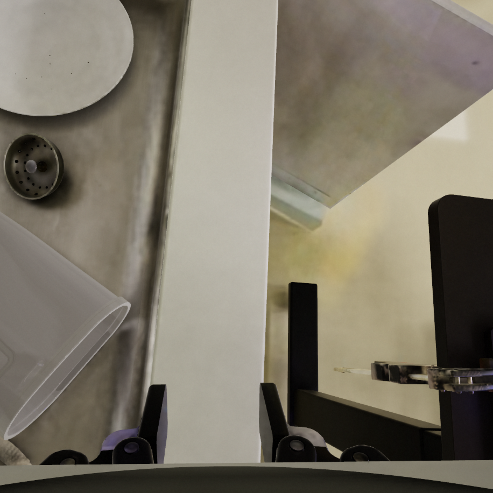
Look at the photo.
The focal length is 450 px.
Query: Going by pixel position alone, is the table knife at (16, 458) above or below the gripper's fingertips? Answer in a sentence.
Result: In the photo, the table knife at (16, 458) is below the gripper's fingertips.
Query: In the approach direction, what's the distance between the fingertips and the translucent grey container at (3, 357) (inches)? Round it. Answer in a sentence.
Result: Measured along the approach axis, the fingertips are short of the translucent grey container at (3, 357) by 9 in.
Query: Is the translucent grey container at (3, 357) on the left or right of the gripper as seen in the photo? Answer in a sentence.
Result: Compared with the jaws, the translucent grey container at (3, 357) is off to the left.
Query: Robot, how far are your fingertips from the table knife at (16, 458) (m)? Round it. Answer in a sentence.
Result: Measured at the fingertips, my distance to the table knife at (16, 458) is 0.39 m.
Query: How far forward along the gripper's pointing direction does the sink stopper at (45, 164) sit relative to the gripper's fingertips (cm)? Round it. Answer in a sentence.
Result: The sink stopper at (45, 164) lies ahead of the gripper tips, along the gripper axis, by 38 cm.
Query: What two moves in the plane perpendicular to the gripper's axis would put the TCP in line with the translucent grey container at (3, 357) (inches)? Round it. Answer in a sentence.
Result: In gripper coordinates, pointing the fingers straight at the translucent grey container at (3, 357) calls for a shift of 8 in left and 4 in down.
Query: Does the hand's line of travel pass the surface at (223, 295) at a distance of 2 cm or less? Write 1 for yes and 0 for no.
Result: 0
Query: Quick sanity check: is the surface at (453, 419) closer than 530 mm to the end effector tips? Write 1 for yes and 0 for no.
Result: 1
